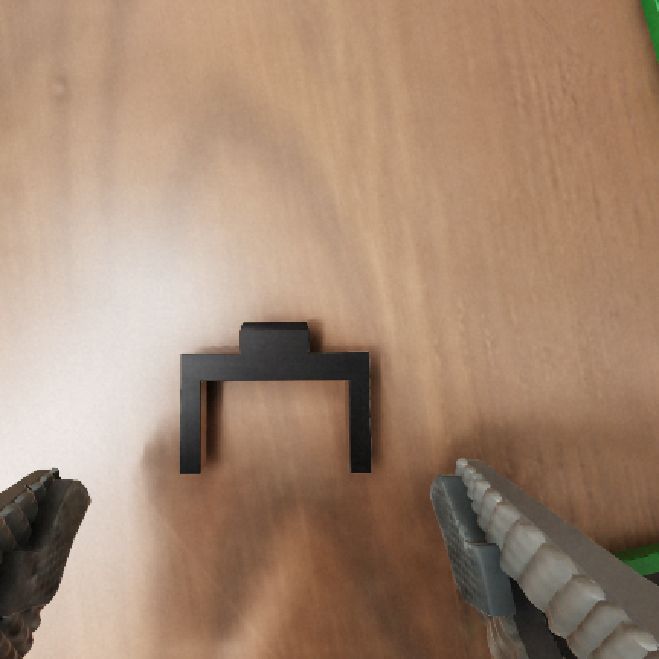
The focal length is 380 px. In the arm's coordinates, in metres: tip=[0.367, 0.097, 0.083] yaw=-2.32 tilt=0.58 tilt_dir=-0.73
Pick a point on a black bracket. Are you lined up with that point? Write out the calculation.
Black bracket: at (270, 343)
Where the gripper would land: (265, 456)
Offset right in the image ~ 0.002 m
Offset up in the image ~ 0.033 m
Image right, in the arm's axes = (cos(yaw), sin(yaw)) = (cos(-2.32), sin(-2.32)) = (-0.681, -0.732)
Image up, in the arm's axes = (-sin(yaw), cos(yaw)) = (0.732, -0.681)
Move = offset right * image right + offset up * image up = 0.002 * (-0.681, -0.732) + 0.033 * (0.732, -0.681) = (0.023, -0.024) m
Target = tip + move = (0.367, 0.097) + (0.023, -0.024) = (0.390, 0.073) m
Distance to move = sqrt(0.023**2 + (-0.024)**2) = 0.033 m
Lined up (within 0.02 m)? 0.033 >= 0.02, so no
